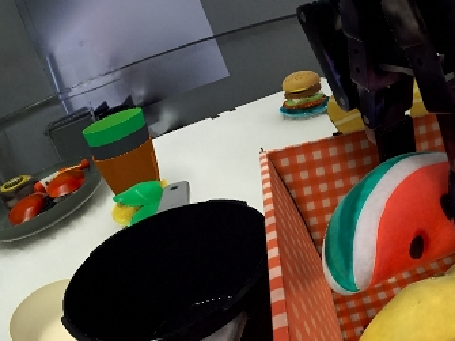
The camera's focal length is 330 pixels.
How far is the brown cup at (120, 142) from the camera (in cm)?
38.6
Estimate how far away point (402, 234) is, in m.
0.109
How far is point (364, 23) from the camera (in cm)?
10.9
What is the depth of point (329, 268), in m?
0.120
